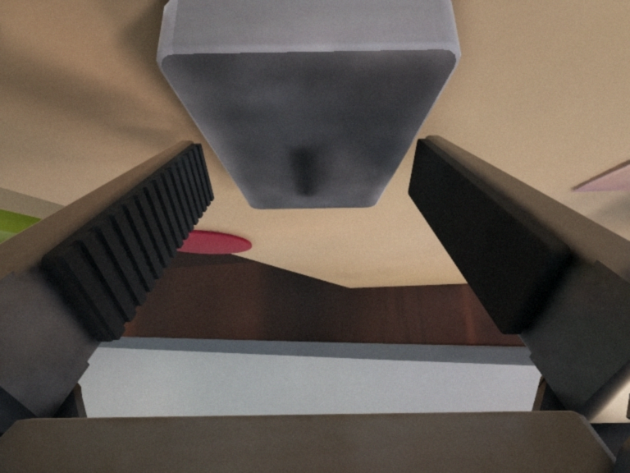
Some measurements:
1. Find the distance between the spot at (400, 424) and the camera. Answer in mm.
21 mm
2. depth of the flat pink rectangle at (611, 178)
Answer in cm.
14.2 cm
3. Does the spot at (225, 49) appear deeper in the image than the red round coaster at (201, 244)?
no
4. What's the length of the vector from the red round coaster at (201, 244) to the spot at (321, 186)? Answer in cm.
19.0 cm
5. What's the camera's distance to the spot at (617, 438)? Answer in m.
0.039 m
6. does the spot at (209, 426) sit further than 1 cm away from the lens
yes
